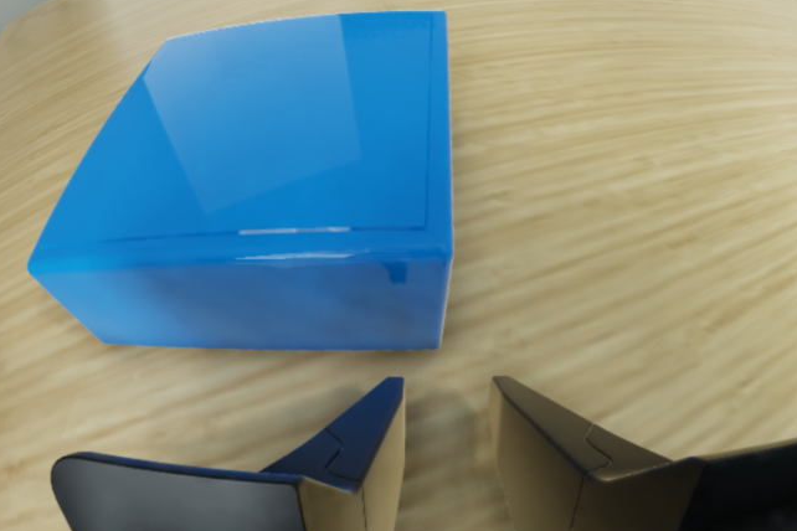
gripper has to go left to reach pixel (261, 376)? Answer: yep
gripper has to go left to reach the blue bin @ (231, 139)? Answer: yep
gripper has to go left to reach pixel (481, 103)? Answer: nope
